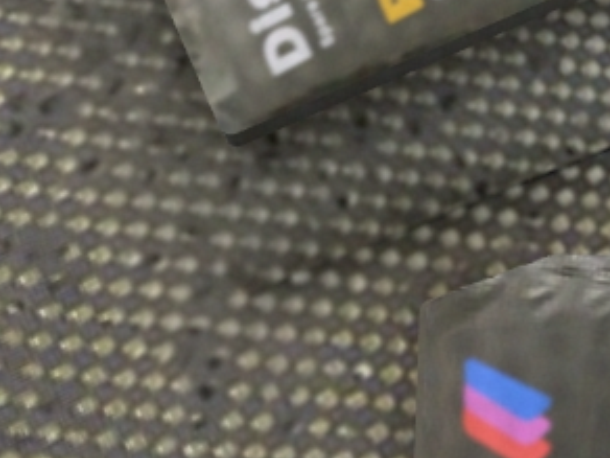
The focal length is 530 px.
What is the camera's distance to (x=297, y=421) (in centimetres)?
11.5

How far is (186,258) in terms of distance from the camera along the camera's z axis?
0.122m

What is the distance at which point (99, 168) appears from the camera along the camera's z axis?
4.97 inches

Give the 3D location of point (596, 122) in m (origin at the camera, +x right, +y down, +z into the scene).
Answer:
(0.071, -0.026, 0.124)

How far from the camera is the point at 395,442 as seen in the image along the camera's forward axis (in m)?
0.113

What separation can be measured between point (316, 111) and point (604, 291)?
0.237 ft

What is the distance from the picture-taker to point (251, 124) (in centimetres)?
11.7

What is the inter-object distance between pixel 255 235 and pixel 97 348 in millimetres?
42

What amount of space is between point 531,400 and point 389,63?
0.249 ft

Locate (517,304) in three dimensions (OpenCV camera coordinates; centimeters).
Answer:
(3.9, 1.4, 9.3)

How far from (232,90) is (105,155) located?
33 mm

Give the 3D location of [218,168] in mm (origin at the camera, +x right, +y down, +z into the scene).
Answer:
(-19, -13, 125)

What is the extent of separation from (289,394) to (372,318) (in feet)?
0.082

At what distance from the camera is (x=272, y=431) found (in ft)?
0.376

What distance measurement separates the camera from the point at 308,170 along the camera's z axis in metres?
0.125

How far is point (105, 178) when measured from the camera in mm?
126

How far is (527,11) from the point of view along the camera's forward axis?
121 millimetres
